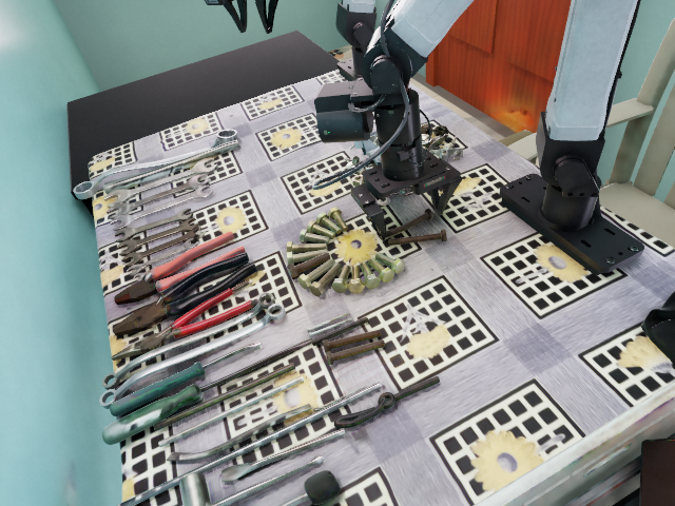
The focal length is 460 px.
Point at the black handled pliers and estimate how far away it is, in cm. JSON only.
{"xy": [141, 317], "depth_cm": 62.8}
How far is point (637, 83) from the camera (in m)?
1.416
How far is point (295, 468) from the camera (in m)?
0.463
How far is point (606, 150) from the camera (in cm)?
161.5
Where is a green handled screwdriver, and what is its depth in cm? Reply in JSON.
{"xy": [166, 407], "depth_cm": 51.4}
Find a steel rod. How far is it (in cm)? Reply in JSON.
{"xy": [164, 442], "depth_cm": 49.9}
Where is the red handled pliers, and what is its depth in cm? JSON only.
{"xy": [171, 332], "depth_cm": 60.2}
